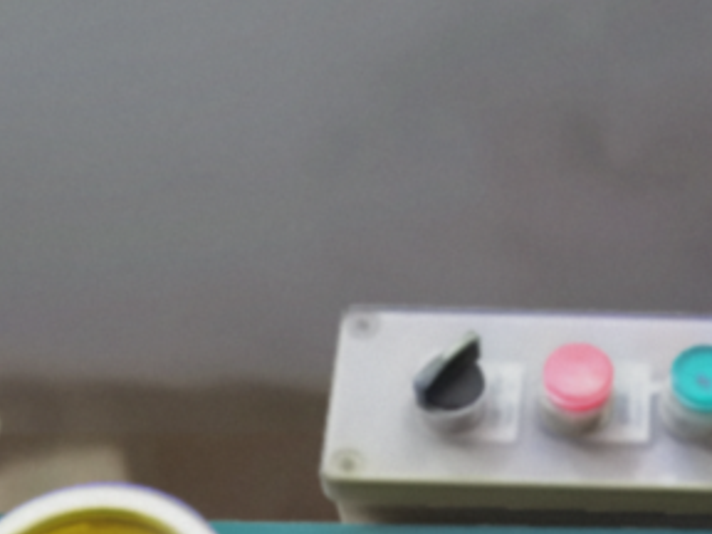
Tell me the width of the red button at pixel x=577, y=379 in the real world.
2.3 centimetres
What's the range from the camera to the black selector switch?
52.1 centimetres
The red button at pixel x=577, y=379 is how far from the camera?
51.9 centimetres
